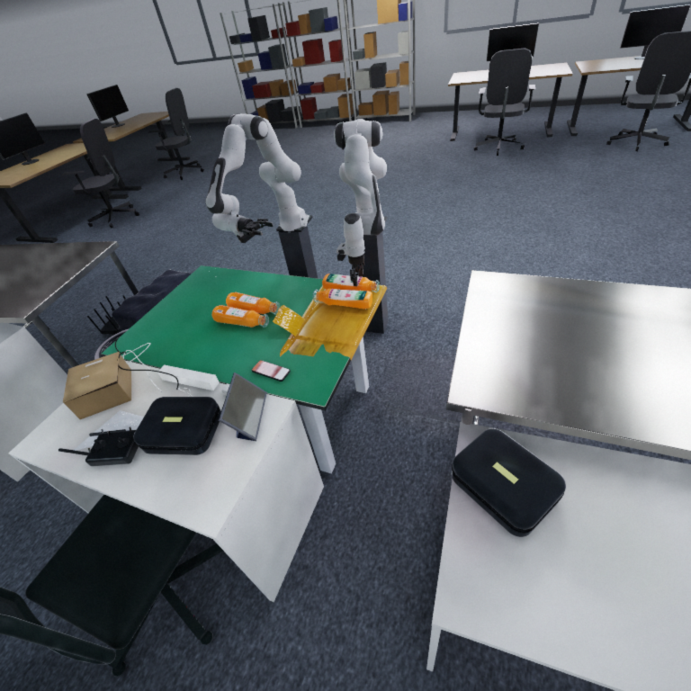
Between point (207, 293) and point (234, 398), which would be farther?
point (207, 293)

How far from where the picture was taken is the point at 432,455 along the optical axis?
201.1 cm

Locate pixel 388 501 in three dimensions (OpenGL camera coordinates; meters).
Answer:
(0.207, -0.758, -1.863)

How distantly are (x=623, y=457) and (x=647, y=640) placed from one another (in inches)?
18.65

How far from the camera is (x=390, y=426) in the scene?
2.177 metres

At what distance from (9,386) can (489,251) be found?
351.3cm

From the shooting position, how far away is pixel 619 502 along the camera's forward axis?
1.069 meters

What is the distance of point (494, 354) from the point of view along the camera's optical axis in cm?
141.6

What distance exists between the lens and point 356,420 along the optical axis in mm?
2234

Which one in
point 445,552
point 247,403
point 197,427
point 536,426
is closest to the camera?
point 445,552

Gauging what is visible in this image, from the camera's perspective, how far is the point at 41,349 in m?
2.218

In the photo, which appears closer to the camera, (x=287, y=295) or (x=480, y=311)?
(x=480, y=311)

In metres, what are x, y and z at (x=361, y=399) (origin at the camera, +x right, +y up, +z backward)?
(0.096, -0.327, -2.346)

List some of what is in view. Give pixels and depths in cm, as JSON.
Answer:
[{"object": "black gadget", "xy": [115, 452], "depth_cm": 136.0}, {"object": "chair", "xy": [140, 545], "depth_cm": 138.1}, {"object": "black case", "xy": [489, 460], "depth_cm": 110.9}, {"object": "carton", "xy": [89, 390], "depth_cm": 150.0}, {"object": "orange bottle", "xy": [341, 298], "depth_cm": 183.0}, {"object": "tablet", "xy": [235, 415], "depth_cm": 136.3}]

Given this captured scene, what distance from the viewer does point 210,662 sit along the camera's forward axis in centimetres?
148.8

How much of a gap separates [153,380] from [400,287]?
205.5 cm

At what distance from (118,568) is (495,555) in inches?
49.07

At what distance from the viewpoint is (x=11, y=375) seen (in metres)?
2.096
